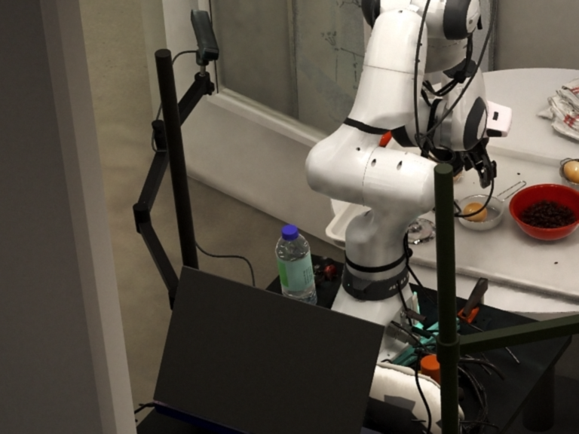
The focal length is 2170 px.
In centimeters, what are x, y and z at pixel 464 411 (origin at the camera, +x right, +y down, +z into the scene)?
(31.6, 35.2, 393.4)

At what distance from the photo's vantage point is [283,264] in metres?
4.12

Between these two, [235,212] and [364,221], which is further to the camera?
[235,212]

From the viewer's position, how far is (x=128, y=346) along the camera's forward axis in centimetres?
545.6

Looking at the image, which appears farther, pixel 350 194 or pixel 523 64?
pixel 523 64

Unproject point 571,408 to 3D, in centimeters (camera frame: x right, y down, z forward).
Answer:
(66.6, 45.2, 513.6)

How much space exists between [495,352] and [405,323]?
186 millimetres

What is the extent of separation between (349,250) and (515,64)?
1.60 meters

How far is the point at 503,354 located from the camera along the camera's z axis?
13.322 feet

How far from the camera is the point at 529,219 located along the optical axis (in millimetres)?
4528

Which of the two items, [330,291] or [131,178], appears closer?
[330,291]

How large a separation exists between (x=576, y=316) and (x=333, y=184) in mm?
532

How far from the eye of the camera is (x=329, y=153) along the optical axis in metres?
3.87

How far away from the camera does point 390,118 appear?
383.5 centimetres

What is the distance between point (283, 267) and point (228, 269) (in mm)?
1574

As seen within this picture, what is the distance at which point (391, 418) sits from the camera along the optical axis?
385.9 centimetres

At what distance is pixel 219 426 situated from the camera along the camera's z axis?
12.303 feet
